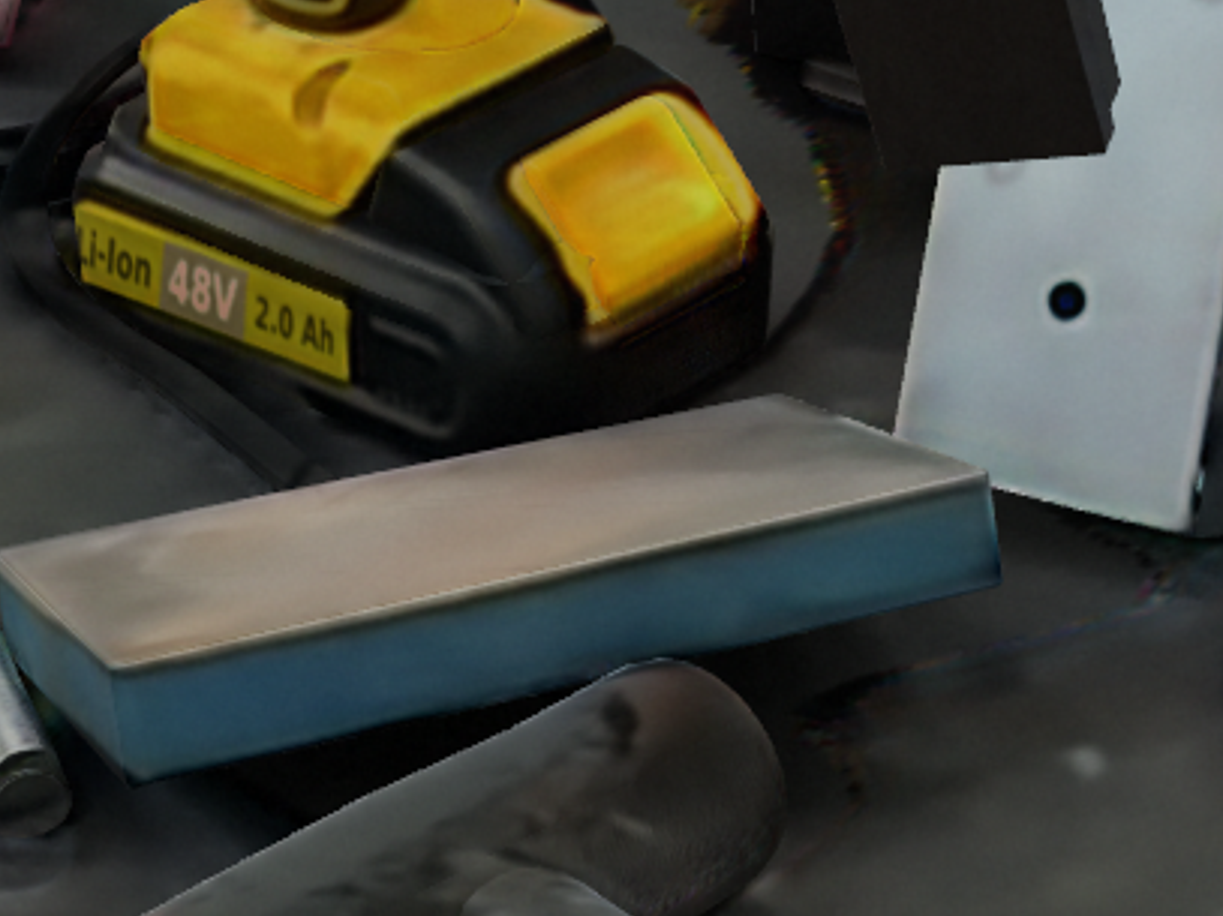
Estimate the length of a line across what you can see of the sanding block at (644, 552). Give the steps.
Physical size ~ 13.4 cm
Opposite edges: (29, 675), (991, 483)
Size in the image = sqrt((991 - 29)**2 + (675 - 483)**2) = 981 px
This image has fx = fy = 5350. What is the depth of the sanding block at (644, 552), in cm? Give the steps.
Depth = focal length * physical size / size in the image = 5350 * 13.4 / 981 = 73.1 cm
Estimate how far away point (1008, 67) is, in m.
0.515
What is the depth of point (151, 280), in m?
0.856
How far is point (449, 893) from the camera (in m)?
0.666
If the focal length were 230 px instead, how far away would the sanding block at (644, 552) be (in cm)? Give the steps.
Depth = focal length * physical size / size in the image = 230 * 13.4 / 981 = 3.1 cm
